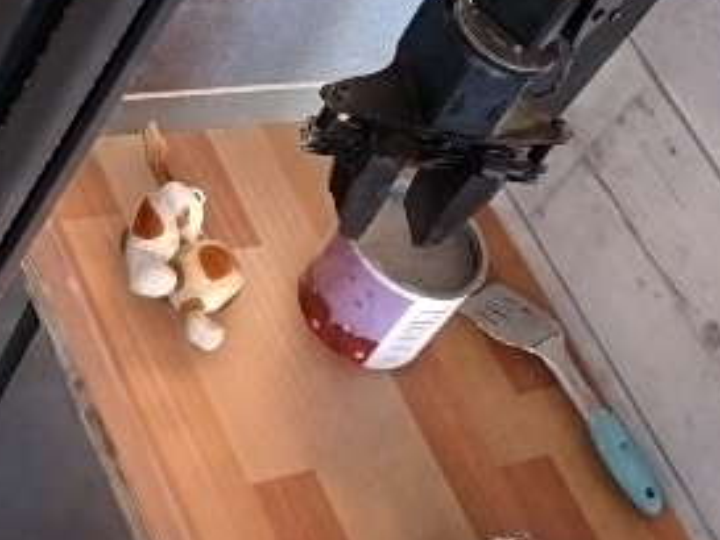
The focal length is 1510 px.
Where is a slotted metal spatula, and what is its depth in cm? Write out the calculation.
Location: (515, 327)
Edge pixels: (484, 289), (651, 474)
Size in pixels = √((651 - 484)² + (474 - 289)²) = 249 px
True size ≈ 11.2 cm
Distance = focal length · true size / size in pixels = 1510 · 11.2 / 249 = 67.9 cm
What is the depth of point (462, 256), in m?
0.635
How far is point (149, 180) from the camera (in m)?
0.652
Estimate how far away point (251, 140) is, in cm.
69.4
